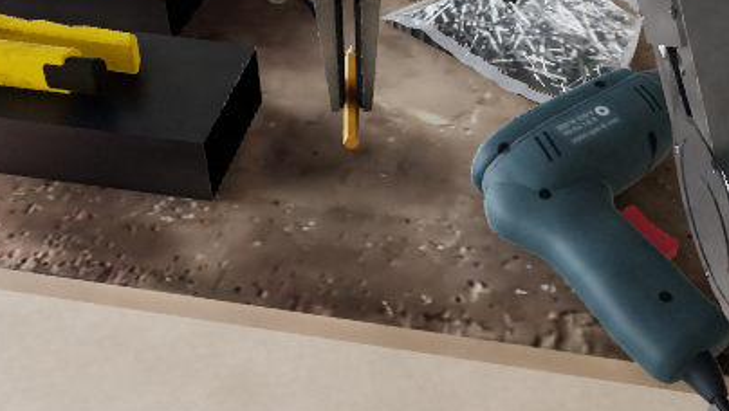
### Is the blue gray electric drill at (x=562, y=164) more distant from the camera than 9 inches?
Yep.

### How far is the long black profile at (x=114, y=136) from where the picture was taken (inches)? A rough figure will do. Tell me briefly.
Around 21 inches.

### Let me know the depth of the spot at (x=621, y=287). Answer in inches. A rough figure will do. Tell me briefly.
Roughly 18 inches.

### Determine whether the spot at (x=417, y=321) is positioned at a distance of less than 7.7 inches from the camera.
Nope.

### What depth would a depth sensor at the camera report for the spot at (x=688, y=15) (inches)? A rough figure will do. Tell me briefly.
Somewhere near 9 inches.

### What's the camera's distance to the spot at (x=432, y=224) (inches)? A rough figure will do. Tell me briefly.
Roughly 21 inches from the viewpoint.

